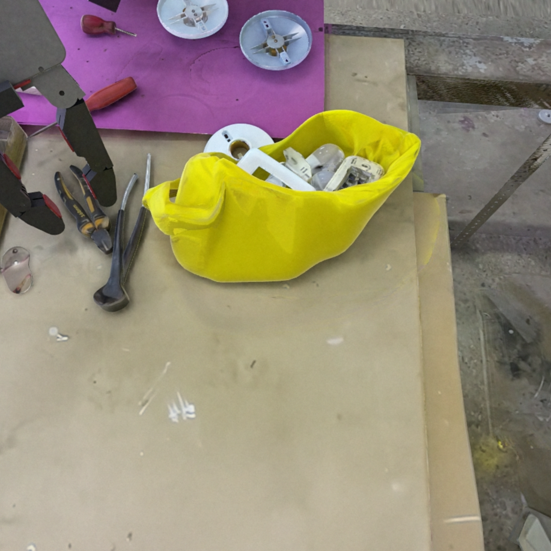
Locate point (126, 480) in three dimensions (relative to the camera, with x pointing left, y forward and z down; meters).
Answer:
(0.181, 0.551, 0.248)

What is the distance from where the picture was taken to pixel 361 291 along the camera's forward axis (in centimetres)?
64.8

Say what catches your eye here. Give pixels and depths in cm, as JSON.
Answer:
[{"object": "white lamp holder", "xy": [203, 17], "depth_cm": 76.7}, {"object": "small flat plate", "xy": [17, 267], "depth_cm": 64.2}, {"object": "red stubby screwdriver", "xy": [95, 21], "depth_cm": 75.5}, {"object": "yellow plastic bag", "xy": [247, 244], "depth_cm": 57.7}, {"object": "white switch plate", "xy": [273, 166], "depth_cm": 63.4}]

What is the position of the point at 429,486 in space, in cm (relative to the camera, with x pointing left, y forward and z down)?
(-19.0, 56.6, 26.0)

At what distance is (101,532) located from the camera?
531 mm

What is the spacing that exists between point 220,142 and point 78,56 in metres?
0.296

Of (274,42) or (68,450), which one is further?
(274,42)

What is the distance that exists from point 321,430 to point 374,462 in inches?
2.95

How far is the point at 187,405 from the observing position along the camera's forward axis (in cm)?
58.5

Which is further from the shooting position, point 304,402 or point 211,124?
point 211,124

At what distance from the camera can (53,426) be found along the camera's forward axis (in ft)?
1.873

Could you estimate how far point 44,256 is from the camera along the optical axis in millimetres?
652

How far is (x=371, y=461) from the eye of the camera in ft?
1.863

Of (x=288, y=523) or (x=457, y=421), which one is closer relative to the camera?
(x=288, y=523)

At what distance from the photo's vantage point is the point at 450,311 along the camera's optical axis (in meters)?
0.648

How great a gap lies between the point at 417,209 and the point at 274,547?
500 millimetres

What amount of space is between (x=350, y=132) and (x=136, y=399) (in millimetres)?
479

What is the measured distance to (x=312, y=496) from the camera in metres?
0.552
